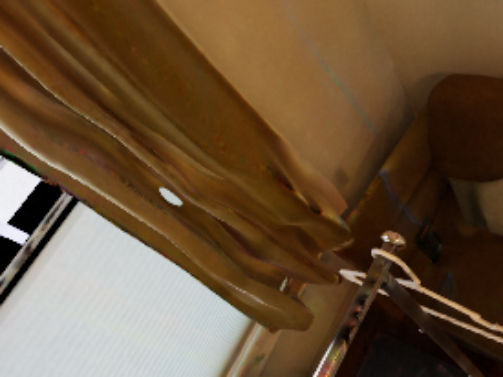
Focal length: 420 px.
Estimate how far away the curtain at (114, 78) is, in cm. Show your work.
Actual span ~ 52.3 cm
Opposite edges: (46, 182), (164, 2)
Span in the image = sqrt((164 - 46)**2 + (182 - 2)**2) = 215 px
Depth = focal length * actual span / span in the image = 420 * 52.3 / 215 = 102.2 cm
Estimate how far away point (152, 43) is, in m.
1.06
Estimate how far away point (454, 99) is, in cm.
167.4
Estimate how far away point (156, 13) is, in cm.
104.5
